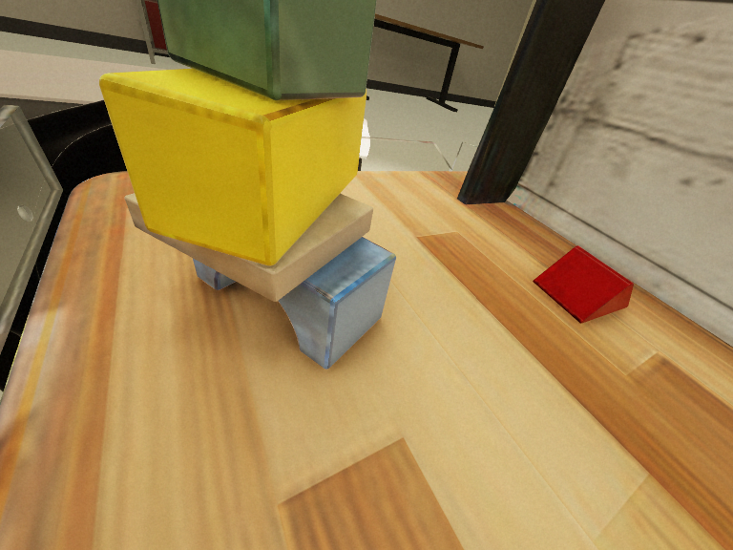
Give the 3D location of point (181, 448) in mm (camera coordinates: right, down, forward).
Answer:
(-40, 39, 74)

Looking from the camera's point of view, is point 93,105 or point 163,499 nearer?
point 163,499

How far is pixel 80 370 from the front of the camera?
3.38 inches

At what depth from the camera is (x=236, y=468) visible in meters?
0.071

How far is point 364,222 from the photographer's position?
0.094m

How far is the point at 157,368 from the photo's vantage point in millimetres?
88

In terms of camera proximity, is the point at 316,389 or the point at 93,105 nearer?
the point at 316,389

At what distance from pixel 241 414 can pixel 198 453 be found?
1.1cm

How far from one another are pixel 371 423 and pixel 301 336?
0.031m

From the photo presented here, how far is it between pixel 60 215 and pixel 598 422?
1.111 ft

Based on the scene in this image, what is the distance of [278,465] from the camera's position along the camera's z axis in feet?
0.238

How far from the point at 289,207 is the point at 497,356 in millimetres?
86

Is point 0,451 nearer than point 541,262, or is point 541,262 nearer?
point 0,451

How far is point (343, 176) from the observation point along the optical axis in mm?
95

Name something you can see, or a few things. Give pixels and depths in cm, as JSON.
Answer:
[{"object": "red triangular block", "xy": [589, 281], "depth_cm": 12.8}, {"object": "yellow block", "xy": [211, 173], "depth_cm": 5.6}, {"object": "blue block", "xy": [348, 306], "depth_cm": 8.2}]

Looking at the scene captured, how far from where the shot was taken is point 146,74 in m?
0.057

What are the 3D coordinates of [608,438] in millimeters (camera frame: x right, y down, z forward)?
(74, 50, 84)

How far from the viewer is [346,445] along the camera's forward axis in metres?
0.077
